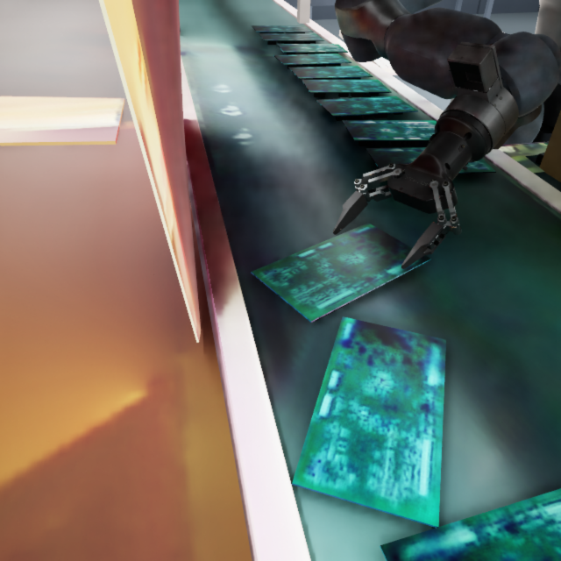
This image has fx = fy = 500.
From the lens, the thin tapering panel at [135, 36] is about 27.7 centimeters away.
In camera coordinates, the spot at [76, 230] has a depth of 63.4 centimeters.
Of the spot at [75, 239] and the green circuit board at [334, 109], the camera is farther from the green circuit board at [334, 109].
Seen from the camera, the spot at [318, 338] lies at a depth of 47.7 centimeters.
